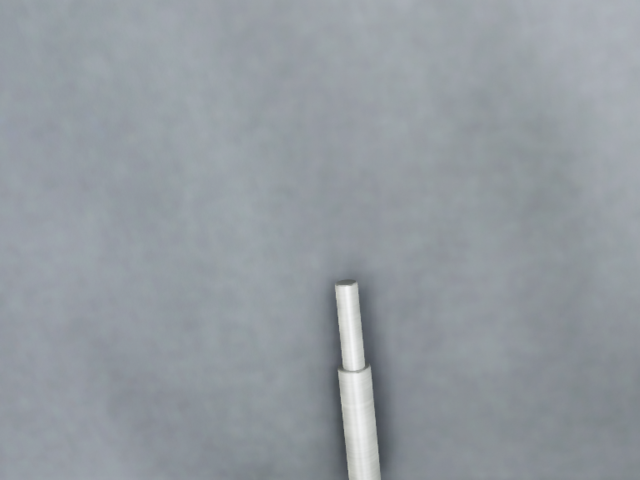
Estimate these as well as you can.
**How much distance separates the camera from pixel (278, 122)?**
About 16.9 centimetres

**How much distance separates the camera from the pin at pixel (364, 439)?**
About 17.8 centimetres

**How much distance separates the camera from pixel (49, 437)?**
About 19.3 centimetres

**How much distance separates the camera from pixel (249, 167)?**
About 17.2 centimetres

